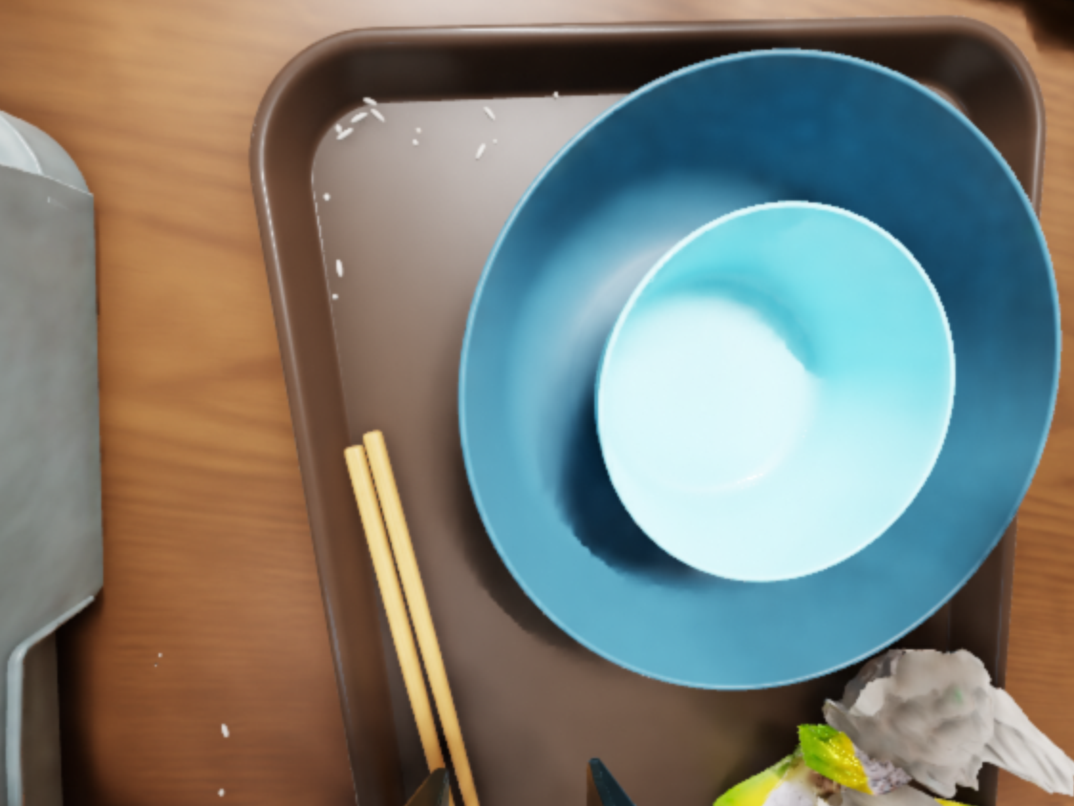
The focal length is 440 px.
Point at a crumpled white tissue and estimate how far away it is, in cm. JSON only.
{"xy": [939, 726], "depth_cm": 20.0}
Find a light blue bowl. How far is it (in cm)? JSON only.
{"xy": [740, 356], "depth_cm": 18.1}
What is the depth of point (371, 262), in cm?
16.7
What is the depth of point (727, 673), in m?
0.155
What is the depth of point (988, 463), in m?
0.163
